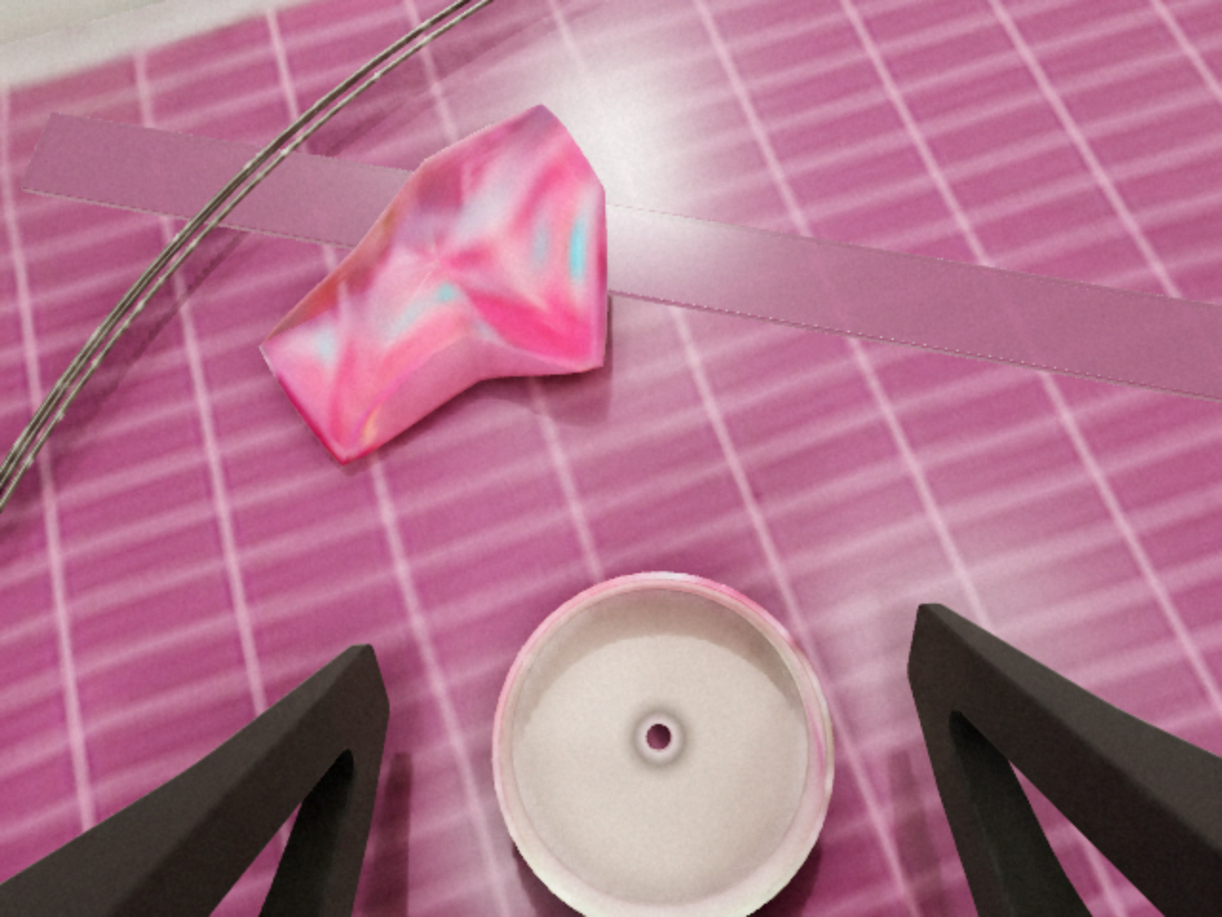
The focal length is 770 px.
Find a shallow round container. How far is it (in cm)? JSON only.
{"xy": [722, 677], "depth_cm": 12.9}
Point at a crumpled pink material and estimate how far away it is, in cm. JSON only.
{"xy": [506, 262], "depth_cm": 13.8}
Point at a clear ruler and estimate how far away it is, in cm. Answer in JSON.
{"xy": [760, 283], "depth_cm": 14.7}
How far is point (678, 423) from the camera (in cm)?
14.6
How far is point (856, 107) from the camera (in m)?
0.17
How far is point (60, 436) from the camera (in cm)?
14.9
